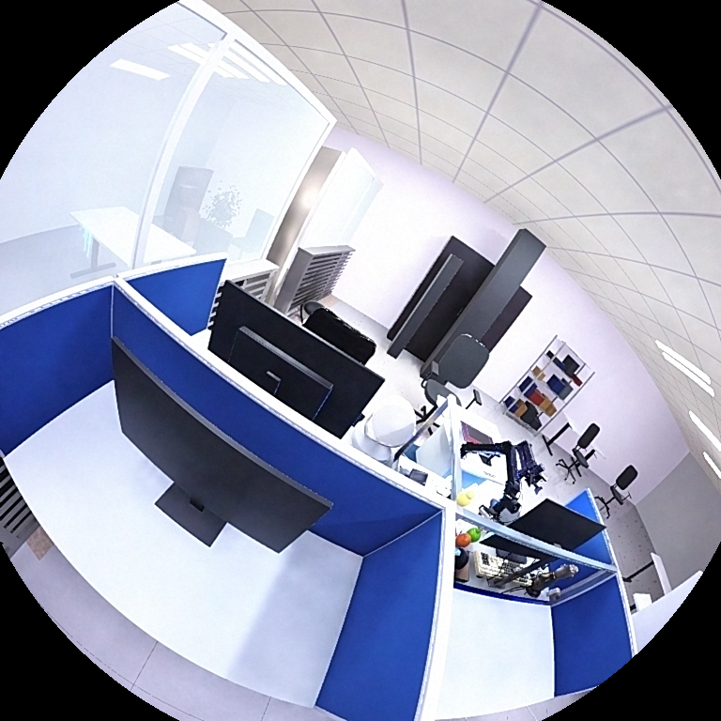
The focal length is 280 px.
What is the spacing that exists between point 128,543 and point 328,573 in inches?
25.20

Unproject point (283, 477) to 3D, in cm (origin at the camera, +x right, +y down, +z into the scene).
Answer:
(-13.0, 19.7, 42.8)

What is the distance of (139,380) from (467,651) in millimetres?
1400

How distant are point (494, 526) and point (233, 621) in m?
0.796

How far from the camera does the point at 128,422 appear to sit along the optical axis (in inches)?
20.82

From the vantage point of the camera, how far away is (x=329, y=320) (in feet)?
5.621

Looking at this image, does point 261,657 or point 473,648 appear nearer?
point 261,657

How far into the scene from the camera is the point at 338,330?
1705 millimetres

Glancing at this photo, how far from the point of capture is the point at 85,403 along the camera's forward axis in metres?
0.665

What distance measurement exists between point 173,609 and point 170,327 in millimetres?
785

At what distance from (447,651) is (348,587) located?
0.498 metres

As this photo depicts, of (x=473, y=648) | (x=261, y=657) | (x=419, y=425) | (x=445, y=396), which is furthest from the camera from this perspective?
(x=419, y=425)

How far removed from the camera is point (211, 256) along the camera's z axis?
107.0cm

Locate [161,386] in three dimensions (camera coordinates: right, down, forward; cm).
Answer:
(-36.7, 4.8, 42.2)

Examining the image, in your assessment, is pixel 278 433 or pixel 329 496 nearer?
pixel 278 433

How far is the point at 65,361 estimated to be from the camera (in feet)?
1.744

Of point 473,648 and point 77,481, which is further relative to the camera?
point 473,648

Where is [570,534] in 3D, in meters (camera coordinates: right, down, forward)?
(0.900, 0.747, 0.783)

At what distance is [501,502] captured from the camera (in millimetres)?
1076

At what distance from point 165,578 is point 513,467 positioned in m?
1.446

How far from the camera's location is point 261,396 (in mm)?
629

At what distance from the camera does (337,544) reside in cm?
83.5

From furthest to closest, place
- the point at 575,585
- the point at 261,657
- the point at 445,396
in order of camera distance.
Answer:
1. the point at 445,396
2. the point at 575,585
3. the point at 261,657
